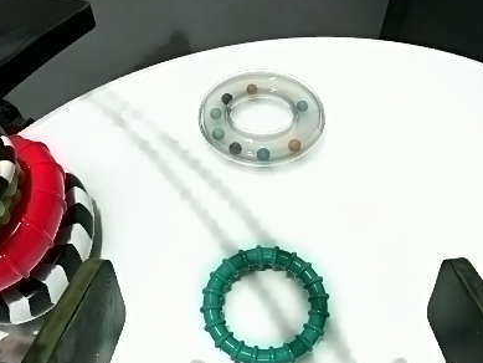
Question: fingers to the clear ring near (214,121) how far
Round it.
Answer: The straight-line distance between the gripper tips and the clear ring near (214,121) is 5 in.

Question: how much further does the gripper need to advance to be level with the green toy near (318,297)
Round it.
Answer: In the pointing direction, the distance still to close between the jaws and the green toy near (318,297) is 2 in.

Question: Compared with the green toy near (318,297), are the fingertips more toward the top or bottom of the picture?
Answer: The fingertips are closer to the top edge than the green toy near (318,297).

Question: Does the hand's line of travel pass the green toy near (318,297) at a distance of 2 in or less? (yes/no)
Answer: no

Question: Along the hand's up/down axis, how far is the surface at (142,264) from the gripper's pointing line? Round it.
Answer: In the eye-in-hand camera, the up/down gap between the gripper's aim and the surface at (142,264) is 2 in down.

